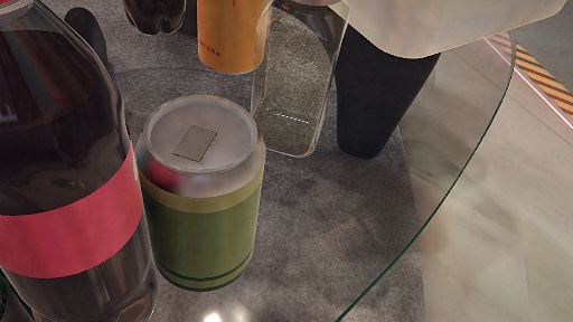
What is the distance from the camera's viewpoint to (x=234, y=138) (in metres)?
0.227

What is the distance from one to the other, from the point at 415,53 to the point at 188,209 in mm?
365

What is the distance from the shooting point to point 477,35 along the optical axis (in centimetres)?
53.4

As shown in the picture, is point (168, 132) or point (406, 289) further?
point (406, 289)

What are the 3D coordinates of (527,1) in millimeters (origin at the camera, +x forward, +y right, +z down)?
(544, 294, -194)

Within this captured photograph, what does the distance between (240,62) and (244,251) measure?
0.225 meters

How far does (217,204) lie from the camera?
0.216 meters

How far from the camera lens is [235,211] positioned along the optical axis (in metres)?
0.229

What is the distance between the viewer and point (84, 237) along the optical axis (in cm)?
16.6

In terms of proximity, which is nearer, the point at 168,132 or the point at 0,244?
the point at 0,244

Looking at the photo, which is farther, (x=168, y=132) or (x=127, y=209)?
(x=168, y=132)

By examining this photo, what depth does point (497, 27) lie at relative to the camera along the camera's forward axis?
54.8 centimetres

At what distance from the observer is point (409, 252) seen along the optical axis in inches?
31.05

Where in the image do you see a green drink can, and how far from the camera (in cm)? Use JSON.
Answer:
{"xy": [199, 190], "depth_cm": 20.9}

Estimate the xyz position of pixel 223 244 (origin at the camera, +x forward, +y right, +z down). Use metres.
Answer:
(0.245, -0.035, 0.046)

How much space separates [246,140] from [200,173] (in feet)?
0.111

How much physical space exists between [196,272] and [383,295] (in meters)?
0.533

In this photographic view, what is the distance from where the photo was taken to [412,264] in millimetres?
773
